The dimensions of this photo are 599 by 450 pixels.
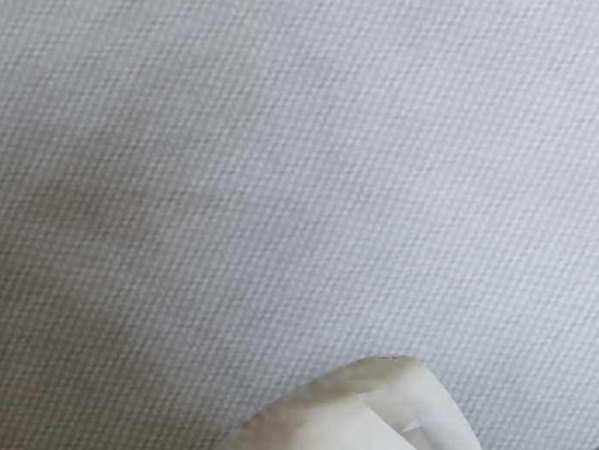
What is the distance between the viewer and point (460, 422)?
0.409ft

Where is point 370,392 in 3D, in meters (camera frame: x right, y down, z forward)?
(0.008, 0.019, 0.117)

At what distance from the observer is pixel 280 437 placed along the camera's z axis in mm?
117

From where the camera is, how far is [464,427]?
125 mm

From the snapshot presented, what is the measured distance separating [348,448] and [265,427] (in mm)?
10

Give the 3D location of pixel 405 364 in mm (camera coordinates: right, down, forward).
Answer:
(13, 17, 122)

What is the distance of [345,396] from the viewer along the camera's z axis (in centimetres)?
11.6

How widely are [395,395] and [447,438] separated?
1.0cm

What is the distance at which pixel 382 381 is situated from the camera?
11.9 cm

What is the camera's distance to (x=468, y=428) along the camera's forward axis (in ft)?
0.410

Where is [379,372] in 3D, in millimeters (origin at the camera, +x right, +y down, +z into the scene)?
(9, 18, 120)

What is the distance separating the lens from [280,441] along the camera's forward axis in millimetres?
117

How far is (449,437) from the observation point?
0.124 m

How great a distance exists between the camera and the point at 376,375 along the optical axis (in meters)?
0.120
